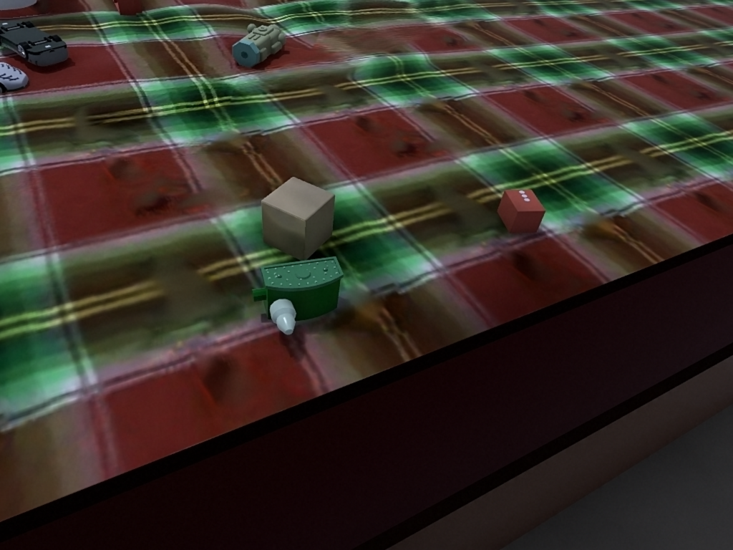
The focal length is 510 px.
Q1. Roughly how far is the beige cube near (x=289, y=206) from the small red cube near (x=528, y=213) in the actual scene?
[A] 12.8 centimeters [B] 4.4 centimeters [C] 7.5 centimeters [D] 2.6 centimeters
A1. A

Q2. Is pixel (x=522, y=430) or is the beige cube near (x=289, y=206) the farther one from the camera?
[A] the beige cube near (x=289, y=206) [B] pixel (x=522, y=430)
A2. B

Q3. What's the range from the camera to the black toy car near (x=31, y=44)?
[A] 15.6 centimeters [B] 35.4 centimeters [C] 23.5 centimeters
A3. B

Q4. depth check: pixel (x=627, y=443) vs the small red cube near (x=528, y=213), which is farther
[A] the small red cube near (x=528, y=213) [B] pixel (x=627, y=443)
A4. B

